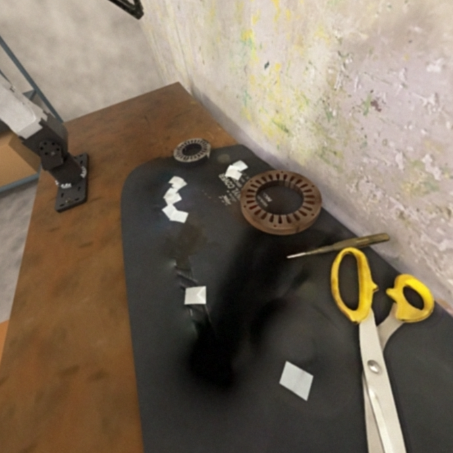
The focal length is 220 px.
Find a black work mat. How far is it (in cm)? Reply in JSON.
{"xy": [215, 429], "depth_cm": 21.8}
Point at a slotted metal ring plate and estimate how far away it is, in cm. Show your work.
Pixel: (197, 162)
Opposite edges: (174, 158), (210, 147)
Size in pixels = sqrt((210 - 174)^2 + (158 - 147)^2) = 38 px
Physical size: about 8.5 cm
Distance = focal length * physical size / size in pixels = 220 * 8.5 / 38 = 49.2 cm
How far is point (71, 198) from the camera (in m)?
0.494
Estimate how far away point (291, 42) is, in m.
0.334
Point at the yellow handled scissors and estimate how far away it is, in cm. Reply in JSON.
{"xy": [385, 443], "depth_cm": 18.9}
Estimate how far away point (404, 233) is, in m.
0.288
